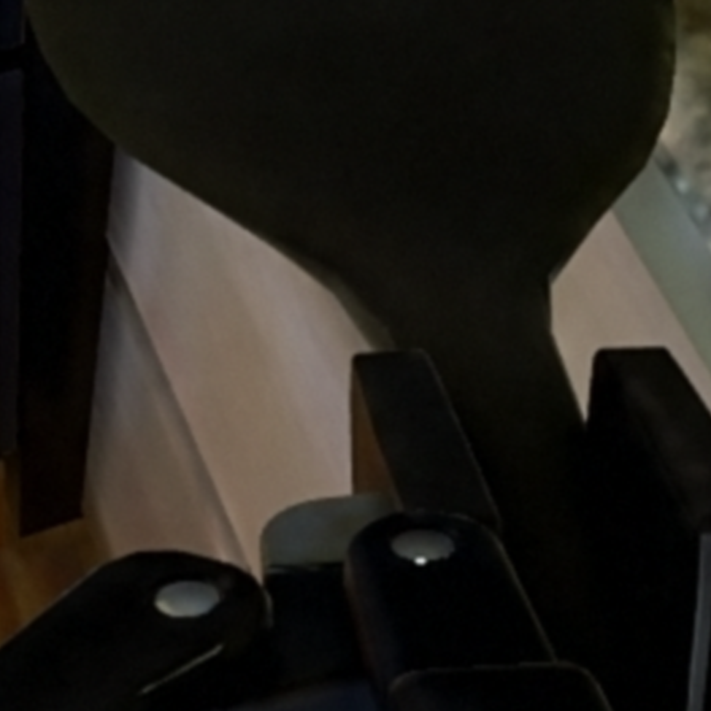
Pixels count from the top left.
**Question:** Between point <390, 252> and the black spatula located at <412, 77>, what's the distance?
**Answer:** 3.6 cm

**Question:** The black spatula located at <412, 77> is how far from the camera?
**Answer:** 21.8 cm

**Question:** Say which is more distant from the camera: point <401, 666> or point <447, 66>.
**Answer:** point <447, 66>

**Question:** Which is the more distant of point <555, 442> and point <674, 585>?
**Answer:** point <555, 442>

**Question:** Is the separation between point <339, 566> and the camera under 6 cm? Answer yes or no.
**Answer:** no

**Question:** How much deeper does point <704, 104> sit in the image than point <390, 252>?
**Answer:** 10.5 cm

